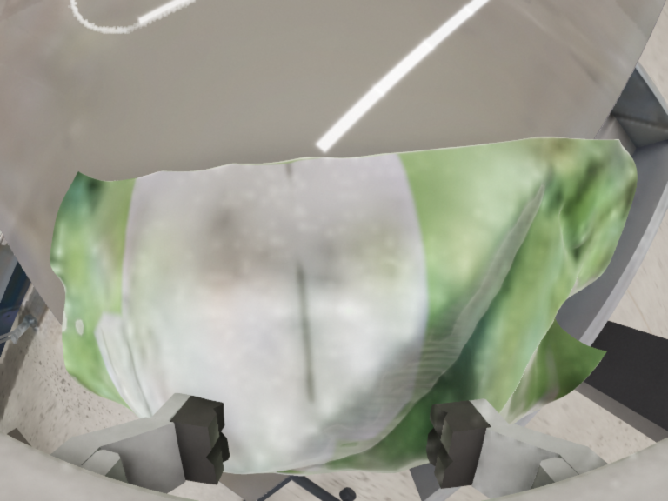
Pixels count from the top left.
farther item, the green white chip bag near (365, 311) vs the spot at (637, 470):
The green white chip bag near (365, 311)
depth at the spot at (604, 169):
87 mm
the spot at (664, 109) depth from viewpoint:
271 mm
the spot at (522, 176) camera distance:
83 mm
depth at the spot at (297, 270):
76 mm
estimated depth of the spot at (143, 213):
92 mm
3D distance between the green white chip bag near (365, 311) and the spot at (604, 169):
92 mm
